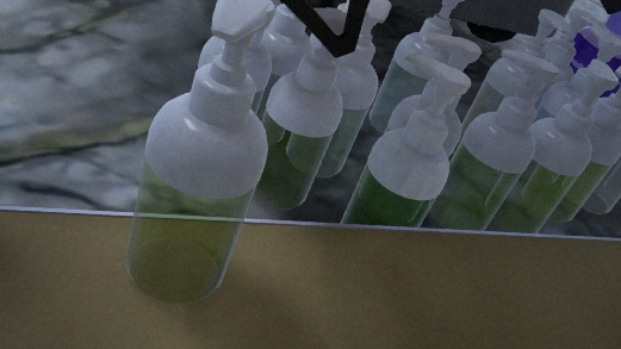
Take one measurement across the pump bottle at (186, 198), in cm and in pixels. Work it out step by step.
True span ≈ 5.0 cm
Opposite edges: (139, 186), (245, 215)
Span in the image = √((245 − 139)² + (215 − 186)²) = 110 px
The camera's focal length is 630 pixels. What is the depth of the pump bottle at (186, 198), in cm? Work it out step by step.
Depth = focal length × true span ÷ span in the image = 630 × 5.0 ÷ 110 = 28.6 cm
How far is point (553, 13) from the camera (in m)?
0.58
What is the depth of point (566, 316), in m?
0.39
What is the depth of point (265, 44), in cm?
48.9
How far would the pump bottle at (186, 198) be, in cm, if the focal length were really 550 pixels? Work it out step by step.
Depth = focal length × true span ÷ span in the image = 550 × 5.0 ÷ 110 = 25.0 cm
